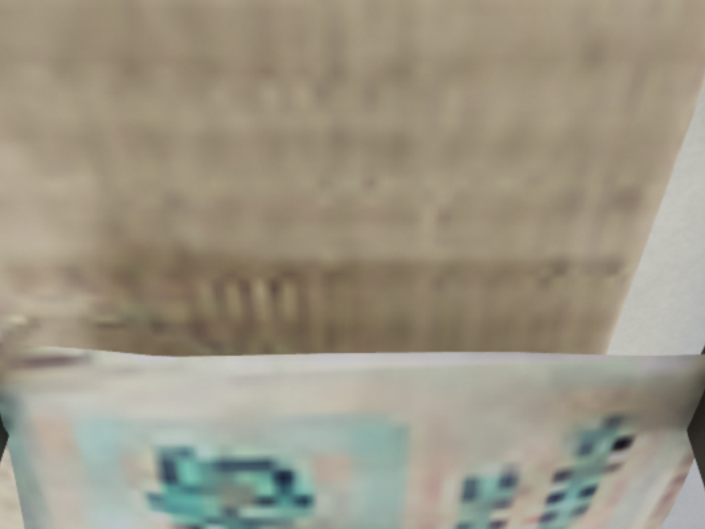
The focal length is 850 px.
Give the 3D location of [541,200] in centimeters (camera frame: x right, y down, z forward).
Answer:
(2.6, -0.9, 11.6)

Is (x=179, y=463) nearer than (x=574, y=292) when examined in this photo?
Yes

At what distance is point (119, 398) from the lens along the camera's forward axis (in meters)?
0.091

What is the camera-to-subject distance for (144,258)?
0.403 ft

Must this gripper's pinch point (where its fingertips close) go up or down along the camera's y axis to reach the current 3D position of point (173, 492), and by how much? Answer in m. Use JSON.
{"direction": "down", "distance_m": 0.020}

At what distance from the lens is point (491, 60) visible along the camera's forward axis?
0.332 ft

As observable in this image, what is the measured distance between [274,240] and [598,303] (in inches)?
2.01

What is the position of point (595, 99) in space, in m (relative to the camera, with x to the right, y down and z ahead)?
(0.030, -0.020, 0.105)

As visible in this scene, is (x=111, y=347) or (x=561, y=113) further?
(x=111, y=347)

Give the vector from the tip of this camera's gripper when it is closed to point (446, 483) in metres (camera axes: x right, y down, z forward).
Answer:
(0.011, 0.018, 0.004)

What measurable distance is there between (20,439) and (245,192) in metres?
0.042

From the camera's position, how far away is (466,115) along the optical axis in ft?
0.350

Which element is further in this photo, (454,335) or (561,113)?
(454,335)

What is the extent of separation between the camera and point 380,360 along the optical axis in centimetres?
8.8

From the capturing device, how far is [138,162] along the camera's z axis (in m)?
0.111

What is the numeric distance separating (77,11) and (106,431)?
47 millimetres

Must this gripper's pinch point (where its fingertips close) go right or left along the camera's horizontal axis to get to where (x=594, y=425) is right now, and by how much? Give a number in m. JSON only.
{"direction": "right", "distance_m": 0.027}

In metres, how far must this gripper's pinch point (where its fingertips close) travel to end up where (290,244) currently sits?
0.030

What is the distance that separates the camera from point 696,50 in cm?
10.1

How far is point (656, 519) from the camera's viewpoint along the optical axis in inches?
4.46

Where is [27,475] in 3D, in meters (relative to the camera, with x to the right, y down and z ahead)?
(-0.040, 0.026, 0.104)

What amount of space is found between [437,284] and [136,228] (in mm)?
45

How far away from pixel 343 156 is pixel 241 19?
0.075 ft

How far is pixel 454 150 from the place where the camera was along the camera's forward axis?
0.362ft

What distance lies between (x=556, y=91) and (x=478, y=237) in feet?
0.082
